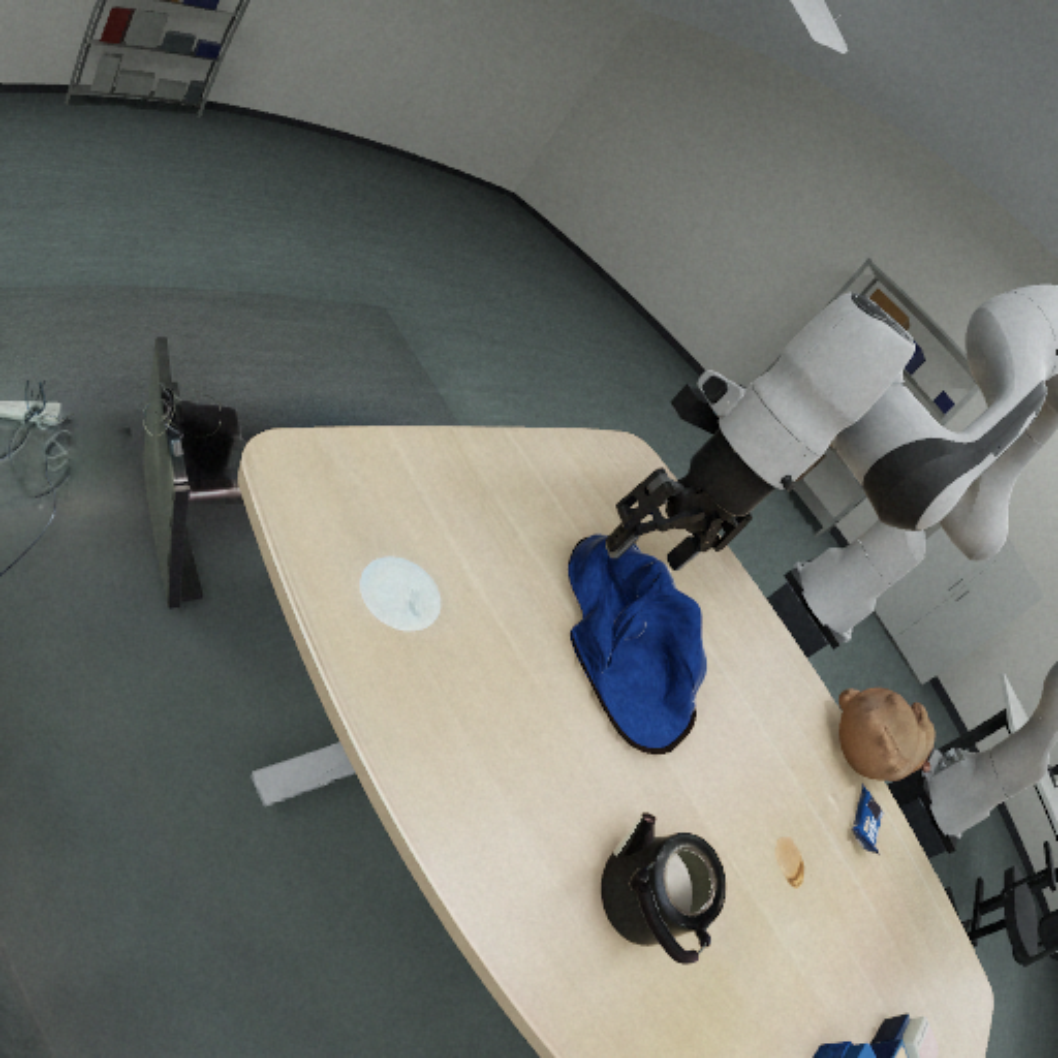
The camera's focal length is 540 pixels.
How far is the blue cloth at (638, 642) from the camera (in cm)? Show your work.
Physical size ≈ 12.9 cm
Edges: (572, 645), (702, 641)
Size in the image = √((702 - 572)² + (645 - 641)²) = 130 px
Depth = focal length · physical size / size in the image = 540 · 12.9 / 130 = 53.6 cm
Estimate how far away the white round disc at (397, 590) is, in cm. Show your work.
Physical size ≈ 7.3 cm
Edges: (370, 563), (430, 623)
Size in the image = √((430 - 370)² + (623 - 563)²) = 85 px
Depth = focal length · physical size / size in the image = 540 · 7.3 / 85 = 46.4 cm
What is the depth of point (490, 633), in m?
0.465
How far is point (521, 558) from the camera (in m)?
0.551
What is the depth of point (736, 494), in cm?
43.9
